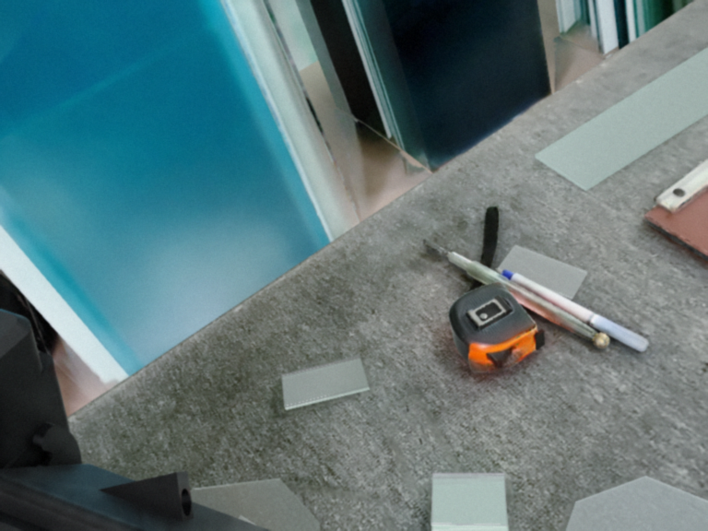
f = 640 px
Question: What's the 3D distance the long glass strip at column 577, row 160 to the black orange tape measure at column 494, row 339? Answer in centimeters.
Answer: approx. 25 cm

Question: depth of the long glass strip at column 577, row 160
Answer in centimeters.
Answer: approx. 65 cm

Question: Is the stacked glass rectangles at column 481, row 509 farther from the camera than the glass cutter at column 554, row 315, or is it the other way around?
Answer: the glass cutter

Question: How much further away from here is the surface at column 324, row 316 than the surface at column 504, row 430? Answer in centimeters.
Answer: approx. 11 cm

